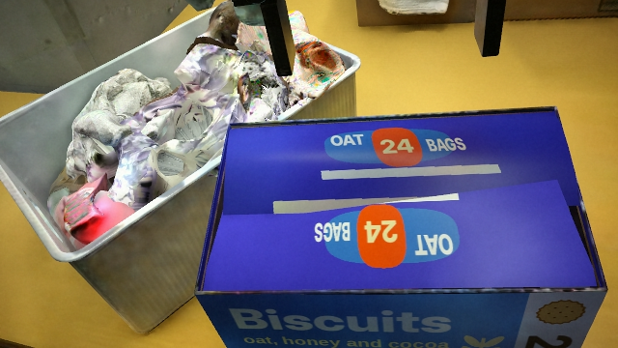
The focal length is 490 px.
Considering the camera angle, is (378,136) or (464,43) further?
(464,43)

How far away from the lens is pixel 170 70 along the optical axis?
2.375ft

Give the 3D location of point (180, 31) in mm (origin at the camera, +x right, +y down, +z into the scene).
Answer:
(-186, -205, 709)

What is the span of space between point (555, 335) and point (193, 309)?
15.34 inches

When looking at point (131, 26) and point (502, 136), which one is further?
point (131, 26)

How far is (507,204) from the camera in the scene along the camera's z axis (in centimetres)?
30.7

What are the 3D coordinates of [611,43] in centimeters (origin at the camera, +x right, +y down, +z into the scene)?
(49.2, -21.1, 79.9)

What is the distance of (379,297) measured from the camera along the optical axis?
0.279 metres

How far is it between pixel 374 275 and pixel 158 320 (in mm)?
343

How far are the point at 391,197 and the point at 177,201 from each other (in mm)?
240

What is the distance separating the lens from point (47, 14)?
2.686ft

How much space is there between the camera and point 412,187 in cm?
32.7

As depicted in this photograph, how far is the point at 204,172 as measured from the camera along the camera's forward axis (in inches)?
18.77

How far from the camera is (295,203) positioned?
0.332 meters

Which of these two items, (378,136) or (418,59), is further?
(418,59)

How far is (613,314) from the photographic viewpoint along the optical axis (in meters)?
0.484

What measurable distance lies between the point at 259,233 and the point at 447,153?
0.141m
